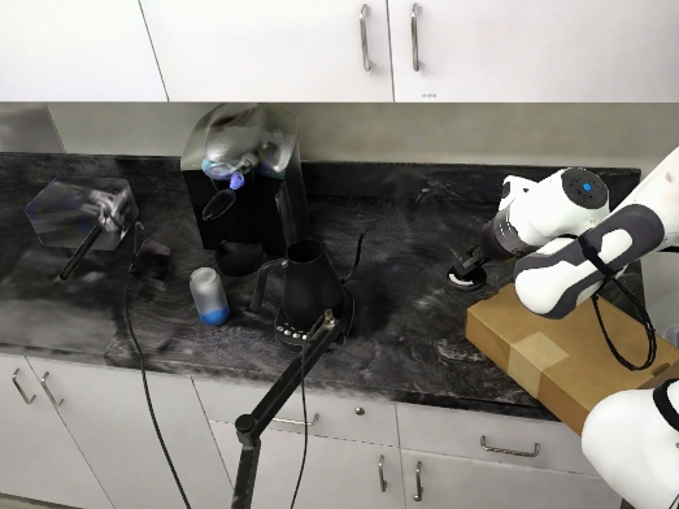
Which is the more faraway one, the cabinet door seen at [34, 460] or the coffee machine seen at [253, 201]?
the cabinet door

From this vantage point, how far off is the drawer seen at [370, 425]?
~1.52m

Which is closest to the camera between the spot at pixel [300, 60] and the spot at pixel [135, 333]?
the spot at pixel [300, 60]

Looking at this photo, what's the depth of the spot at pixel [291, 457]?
~1.68m

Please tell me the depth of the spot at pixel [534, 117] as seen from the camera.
~1.65m

